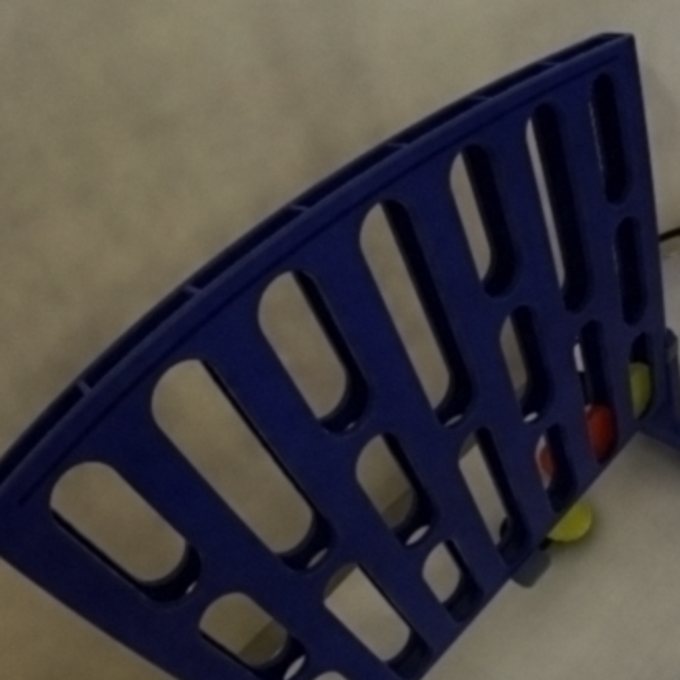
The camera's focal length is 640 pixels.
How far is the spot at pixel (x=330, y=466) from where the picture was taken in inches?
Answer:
Approximately 7.4 inches
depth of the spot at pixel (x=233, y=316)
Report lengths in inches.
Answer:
Approximately 6.2 inches
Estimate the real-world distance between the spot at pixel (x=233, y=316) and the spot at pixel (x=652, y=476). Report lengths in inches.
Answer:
Approximately 11.1 inches
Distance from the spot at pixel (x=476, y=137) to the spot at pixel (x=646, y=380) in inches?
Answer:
Approximately 7.3 inches
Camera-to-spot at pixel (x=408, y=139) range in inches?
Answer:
Approximately 7.4 inches
